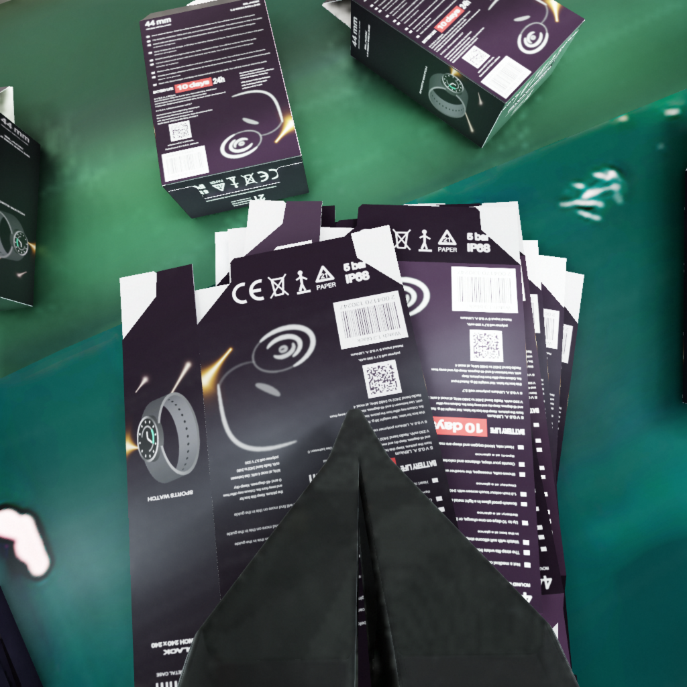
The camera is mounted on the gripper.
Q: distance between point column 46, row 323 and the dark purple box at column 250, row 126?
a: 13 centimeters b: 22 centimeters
b

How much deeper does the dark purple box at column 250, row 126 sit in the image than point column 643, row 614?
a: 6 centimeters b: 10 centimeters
a

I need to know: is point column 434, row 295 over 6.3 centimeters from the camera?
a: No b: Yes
b

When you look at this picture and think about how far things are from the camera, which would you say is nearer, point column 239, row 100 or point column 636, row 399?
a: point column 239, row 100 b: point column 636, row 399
b

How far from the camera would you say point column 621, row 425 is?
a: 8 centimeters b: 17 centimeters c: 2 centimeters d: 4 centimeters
b

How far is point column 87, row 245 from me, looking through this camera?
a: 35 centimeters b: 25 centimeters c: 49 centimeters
b

